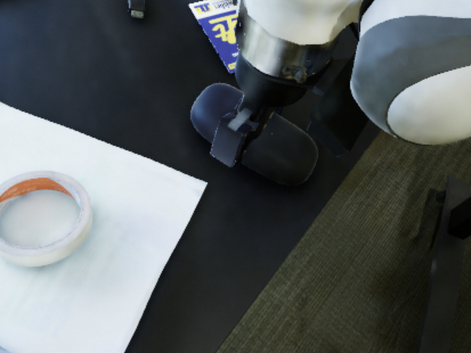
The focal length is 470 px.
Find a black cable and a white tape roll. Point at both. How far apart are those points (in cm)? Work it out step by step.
Black cable: at (137, 0), depth ≈ 62.9 cm
White tape roll: at (57, 182), depth ≈ 47.9 cm
Gap in the image plane ≈ 23.5 cm
Depth gap = 62.9 − 47.9 = 15.0 cm
Straight-line distance = √(gap in the image plane² + depth gap²) = √(23.5² + 15.0²) = 27.9 cm
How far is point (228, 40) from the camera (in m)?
0.64
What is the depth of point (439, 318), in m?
1.17
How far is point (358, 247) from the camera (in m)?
1.33
